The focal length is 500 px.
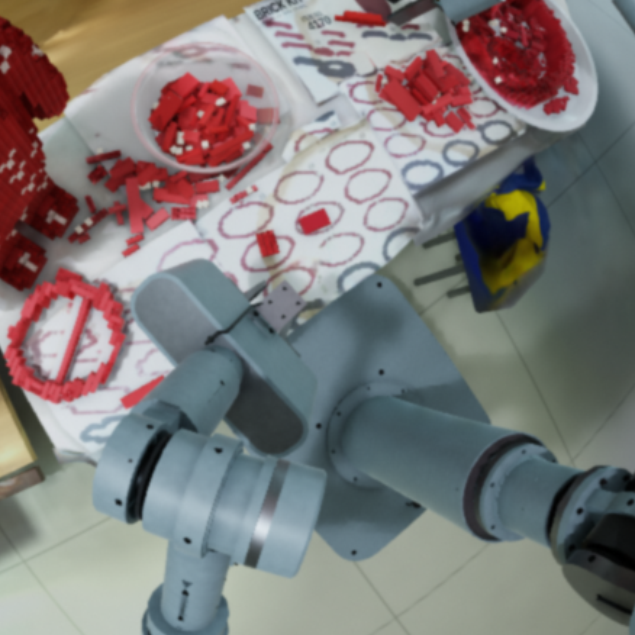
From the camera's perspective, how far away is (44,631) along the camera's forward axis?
1203 mm

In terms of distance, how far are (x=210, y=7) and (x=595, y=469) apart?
45.39 inches

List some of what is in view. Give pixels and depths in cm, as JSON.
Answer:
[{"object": "white instruction sheet", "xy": [313, 52], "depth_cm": 67.7}]

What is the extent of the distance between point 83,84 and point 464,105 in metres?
0.78

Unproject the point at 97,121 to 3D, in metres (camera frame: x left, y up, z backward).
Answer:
(0.297, 0.265, -0.590)

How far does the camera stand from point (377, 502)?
1.12m

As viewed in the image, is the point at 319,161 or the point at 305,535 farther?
the point at 319,161

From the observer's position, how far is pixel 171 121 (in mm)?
589

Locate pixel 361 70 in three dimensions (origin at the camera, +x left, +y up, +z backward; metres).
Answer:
(-0.078, 0.376, -0.697)

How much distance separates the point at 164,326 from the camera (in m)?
0.33

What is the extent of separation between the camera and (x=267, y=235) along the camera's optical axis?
0.64 meters

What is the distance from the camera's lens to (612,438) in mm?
1772

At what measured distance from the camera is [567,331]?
172.4 centimetres

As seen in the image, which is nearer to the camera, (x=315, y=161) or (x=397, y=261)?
(x=315, y=161)

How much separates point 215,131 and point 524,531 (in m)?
0.63

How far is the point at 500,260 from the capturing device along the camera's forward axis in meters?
1.11

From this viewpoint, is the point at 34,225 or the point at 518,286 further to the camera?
the point at 518,286

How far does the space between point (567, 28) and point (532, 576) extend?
5.940ft
